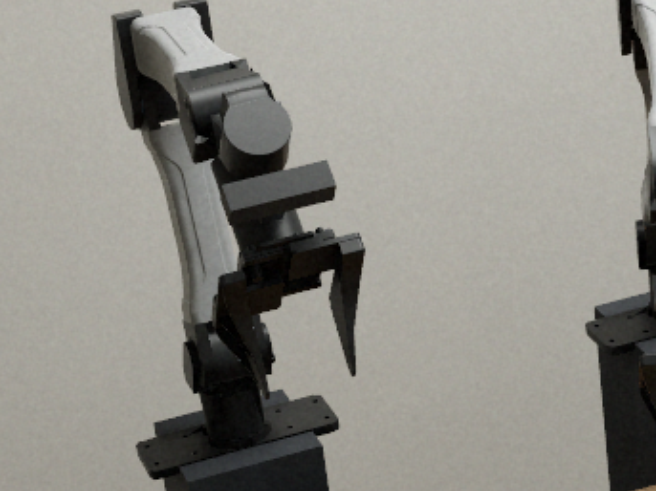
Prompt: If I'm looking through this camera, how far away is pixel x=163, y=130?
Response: 2.25 m.

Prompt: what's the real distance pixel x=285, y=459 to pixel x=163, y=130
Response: 0.35 m.

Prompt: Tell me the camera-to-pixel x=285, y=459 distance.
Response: 2.31 m.

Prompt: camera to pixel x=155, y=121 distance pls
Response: 2.24 m.

